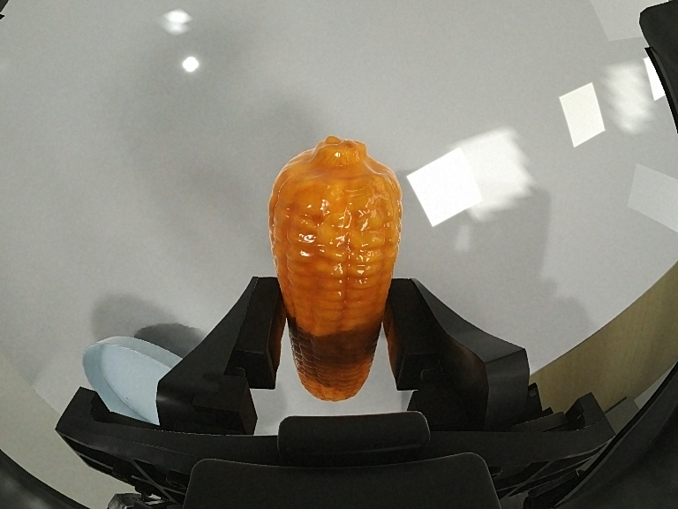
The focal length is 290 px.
The depth at the orange corn at [329, 320] is 3.6 inches.
Relative to the camera, the spot at pixel [314, 246] sits at a depth of 3.1 inches.
The spot at pixel [216, 413] lies at roughly 2.4 inches from the camera.
